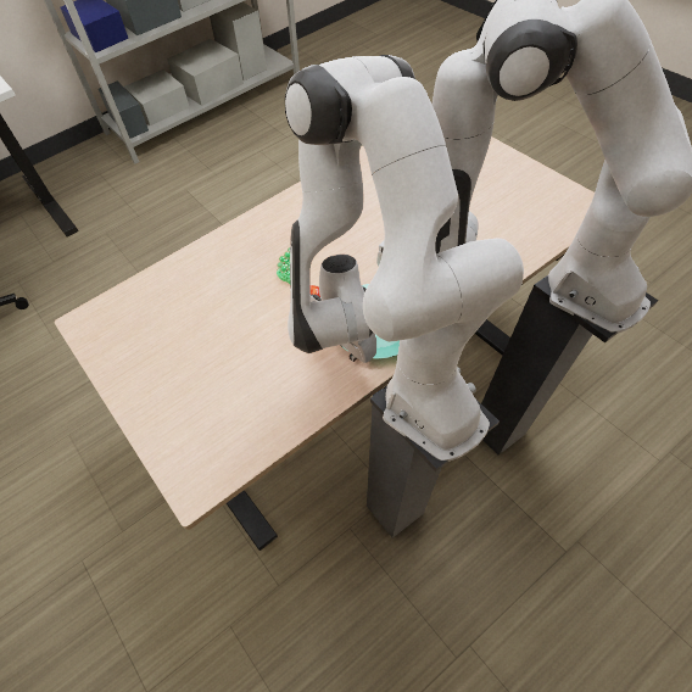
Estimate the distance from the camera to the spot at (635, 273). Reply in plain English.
Seen from the camera, the spot at (635, 273) lies at a depth of 1.13 m.

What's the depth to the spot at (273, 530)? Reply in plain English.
The estimated depth of the spot at (273, 530) from the camera is 1.62 m.

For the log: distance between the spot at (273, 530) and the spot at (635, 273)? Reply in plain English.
Measured in 3D, the distance from the spot at (273, 530) to the spot at (635, 273) is 1.27 m.

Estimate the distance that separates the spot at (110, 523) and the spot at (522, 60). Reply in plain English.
The spot at (110, 523) and the spot at (522, 60) sit about 1.77 m from each other.

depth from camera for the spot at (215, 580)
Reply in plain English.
The depth at the spot at (215, 580) is 1.56 m.

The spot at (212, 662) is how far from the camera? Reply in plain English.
From where the picture was taken, the spot at (212, 662) is about 1.41 m away.

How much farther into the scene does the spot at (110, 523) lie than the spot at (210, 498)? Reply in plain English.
Seen from the camera, the spot at (110, 523) lies further off than the spot at (210, 498) by about 0.63 m.

